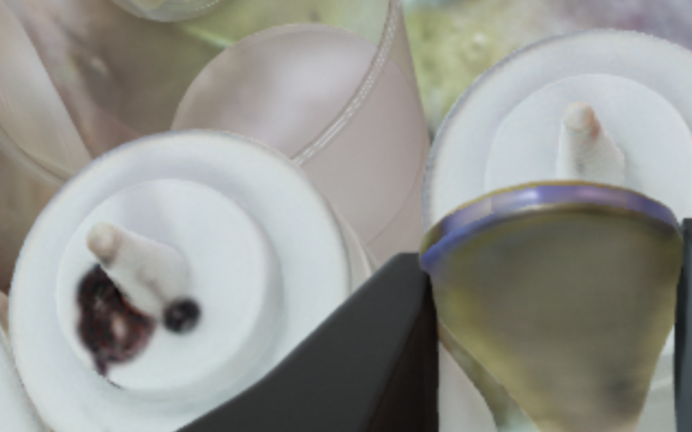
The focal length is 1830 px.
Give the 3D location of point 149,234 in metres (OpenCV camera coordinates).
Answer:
(-0.032, 0.003, 0.304)

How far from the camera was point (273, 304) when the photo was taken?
304 mm

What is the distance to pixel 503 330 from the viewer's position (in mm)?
140

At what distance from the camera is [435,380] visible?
0.439 feet

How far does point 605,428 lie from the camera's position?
177 millimetres

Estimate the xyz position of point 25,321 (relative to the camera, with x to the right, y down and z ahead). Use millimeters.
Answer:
(-53, 18, 315)

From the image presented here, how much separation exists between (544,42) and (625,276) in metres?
0.186

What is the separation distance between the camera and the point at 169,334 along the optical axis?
0.979 feet

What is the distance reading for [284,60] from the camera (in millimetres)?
482

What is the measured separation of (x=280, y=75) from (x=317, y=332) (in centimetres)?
37.3

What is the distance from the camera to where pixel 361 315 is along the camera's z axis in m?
0.114

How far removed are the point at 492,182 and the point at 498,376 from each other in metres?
0.143

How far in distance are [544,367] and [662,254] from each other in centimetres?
3.0

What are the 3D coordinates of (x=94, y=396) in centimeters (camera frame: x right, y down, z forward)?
(-4.1, 2.9, 30.9)

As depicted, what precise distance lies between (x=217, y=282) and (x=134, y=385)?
21mm

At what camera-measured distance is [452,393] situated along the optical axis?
0.413 m

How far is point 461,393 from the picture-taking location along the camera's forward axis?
429 mm
